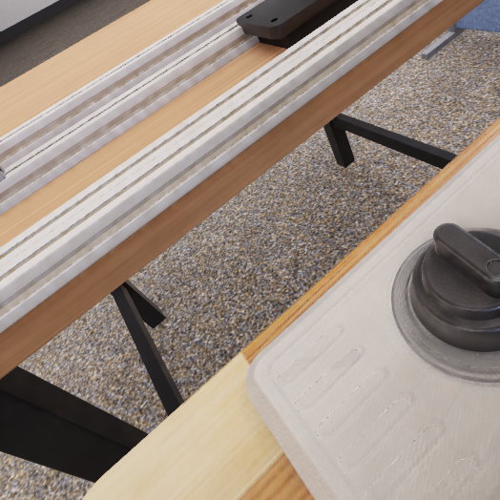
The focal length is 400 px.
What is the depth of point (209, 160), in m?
0.235
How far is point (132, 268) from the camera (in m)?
0.234
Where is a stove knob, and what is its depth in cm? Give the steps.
Location: (494, 312)
Edges: (465, 350), (494, 233)
Size in the image = √((494 - 465)² + (350 - 233)²) = 121 px
True size ≈ 3.2 cm
Depth = focal length × true size / size in the image = 400 × 3.2 / 121 = 10.6 cm
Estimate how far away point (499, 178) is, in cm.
14.4
